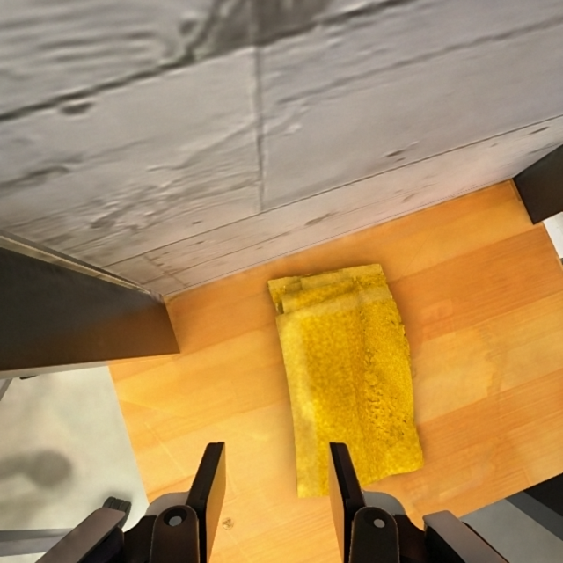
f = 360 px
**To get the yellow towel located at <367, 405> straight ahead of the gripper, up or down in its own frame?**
down

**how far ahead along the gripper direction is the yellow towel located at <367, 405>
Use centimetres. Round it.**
13 centimetres

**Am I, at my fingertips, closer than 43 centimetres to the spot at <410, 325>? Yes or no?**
yes

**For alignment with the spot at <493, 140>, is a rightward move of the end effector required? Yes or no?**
yes

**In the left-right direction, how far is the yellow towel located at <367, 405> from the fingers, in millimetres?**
right 70 millimetres

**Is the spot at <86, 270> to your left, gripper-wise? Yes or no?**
yes

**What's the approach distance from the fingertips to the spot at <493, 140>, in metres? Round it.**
0.07 metres

